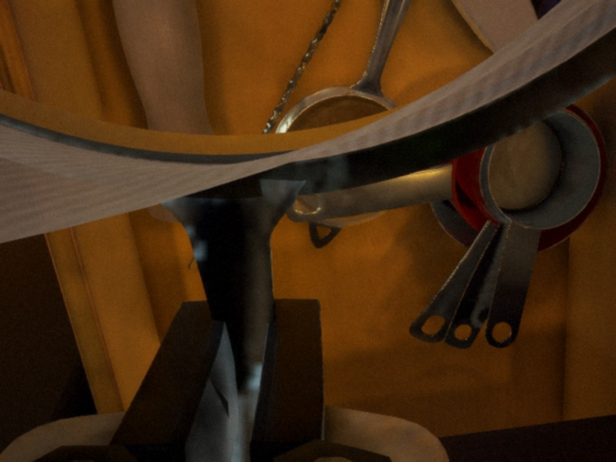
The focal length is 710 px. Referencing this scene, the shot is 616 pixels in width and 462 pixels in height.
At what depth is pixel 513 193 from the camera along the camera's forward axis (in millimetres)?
355

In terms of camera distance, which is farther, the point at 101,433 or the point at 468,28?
the point at 468,28

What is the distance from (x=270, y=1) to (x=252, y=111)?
2.16 inches

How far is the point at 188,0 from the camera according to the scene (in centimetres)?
31.0

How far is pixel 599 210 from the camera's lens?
0.356 metres

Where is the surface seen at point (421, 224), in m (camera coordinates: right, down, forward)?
(0.063, -0.003, 0.394)

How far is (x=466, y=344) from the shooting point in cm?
35.9

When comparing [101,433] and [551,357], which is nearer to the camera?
[101,433]

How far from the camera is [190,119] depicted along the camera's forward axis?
1.075 ft

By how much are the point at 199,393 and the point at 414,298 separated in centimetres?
34.8

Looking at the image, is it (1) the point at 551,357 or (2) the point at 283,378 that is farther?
(1) the point at 551,357

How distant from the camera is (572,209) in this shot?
13.39 inches

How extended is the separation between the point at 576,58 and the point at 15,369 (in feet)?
1.279

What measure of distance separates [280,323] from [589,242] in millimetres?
322

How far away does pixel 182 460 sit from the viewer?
0.064m

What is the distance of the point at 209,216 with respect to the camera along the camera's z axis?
0.072 meters

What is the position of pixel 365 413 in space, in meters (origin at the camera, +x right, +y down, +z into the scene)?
(0.006, 0.020, 0.076)
